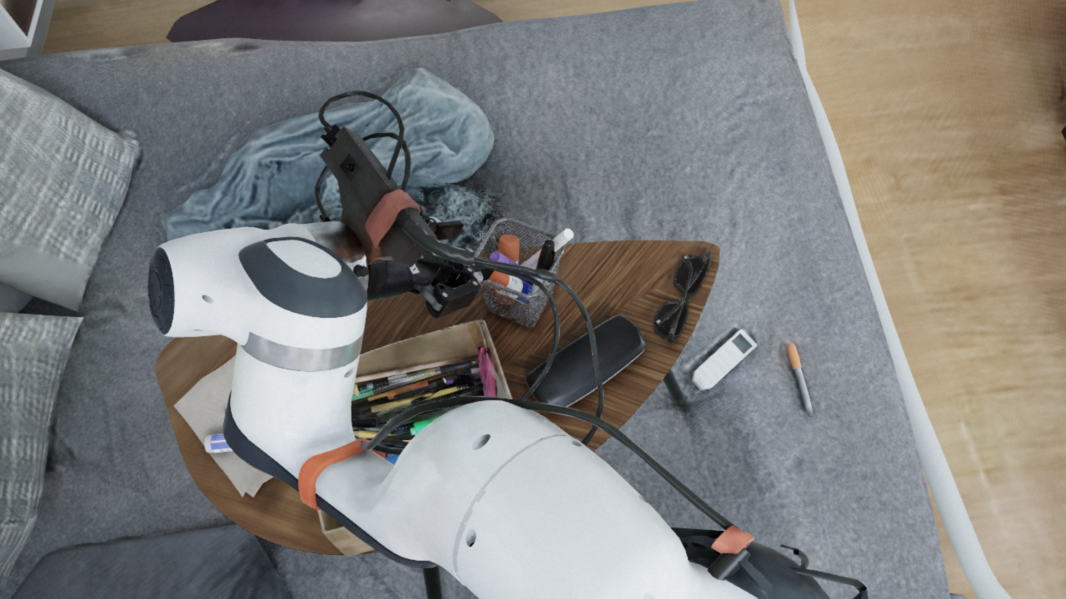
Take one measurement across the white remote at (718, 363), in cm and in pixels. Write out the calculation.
Actual size ≈ 13.9 cm
Edges: (696, 385), (749, 336)
Size in the image = √((749 - 696)² + (385 - 336)²) = 72 px
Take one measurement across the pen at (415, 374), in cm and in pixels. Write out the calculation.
Actual size ≈ 14.5 cm
Edges: (360, 387), (477, 361)
Size in the image = √((477 - 360)² + (387 - 361)²) = 120 px
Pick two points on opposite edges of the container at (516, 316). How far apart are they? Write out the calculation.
Actual size ≈ 8.2 cm
Edges: (483, 299), (543, 309)
Size in the image = √((543 - 483)² + (309 - 299)²) = 61 px
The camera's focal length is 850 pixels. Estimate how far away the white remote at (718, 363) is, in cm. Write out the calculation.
Distance = focal length × actual size / size in the image = 850 × 13.9 / 72 = 164.1 cm
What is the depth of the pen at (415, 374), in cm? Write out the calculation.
Distance = focal length × actual size / size in the image = 850 × 14.5 / 120 = 102.7 cm
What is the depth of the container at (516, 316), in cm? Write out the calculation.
Distance = focal length × actual size / size in the image = 850 × 8.2 / 61 = 114.3 cm
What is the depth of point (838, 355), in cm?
158.2
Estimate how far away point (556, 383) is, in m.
1.038
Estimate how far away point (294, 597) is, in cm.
141.0
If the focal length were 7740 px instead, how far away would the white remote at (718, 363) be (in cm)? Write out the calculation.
Distance = focal length × actual size / size in the image = 7740 × 13.9 / 72 = 1494.2 cm
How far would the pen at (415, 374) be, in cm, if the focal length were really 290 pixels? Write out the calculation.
Distance = focal length × actual size / size in the image = 290 × 14.5 / 120 = 35.0 cm
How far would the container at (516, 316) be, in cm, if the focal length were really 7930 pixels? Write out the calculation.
Distance = focal length × actual size / size in the image = 7930 × 8.2 / 61 = 1066.0 cm
